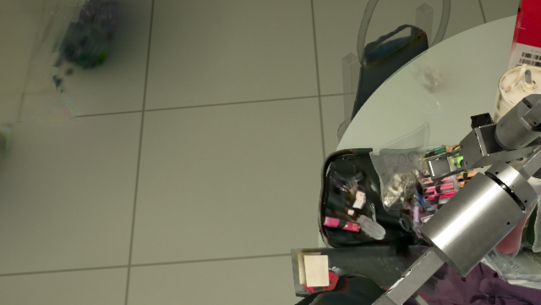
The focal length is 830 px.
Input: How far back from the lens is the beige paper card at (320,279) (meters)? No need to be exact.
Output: 1.5 metres
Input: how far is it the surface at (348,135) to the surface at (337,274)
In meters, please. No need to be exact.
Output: 0.3 metres
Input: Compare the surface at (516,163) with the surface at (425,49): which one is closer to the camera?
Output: the surface at (516,163)
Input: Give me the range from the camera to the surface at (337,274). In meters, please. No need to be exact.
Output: 1.5 metres
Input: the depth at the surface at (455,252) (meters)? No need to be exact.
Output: 0.9 metres
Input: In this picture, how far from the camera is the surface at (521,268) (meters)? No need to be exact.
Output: 1.5 metres
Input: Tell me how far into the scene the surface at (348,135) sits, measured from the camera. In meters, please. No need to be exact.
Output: 1.7 metres
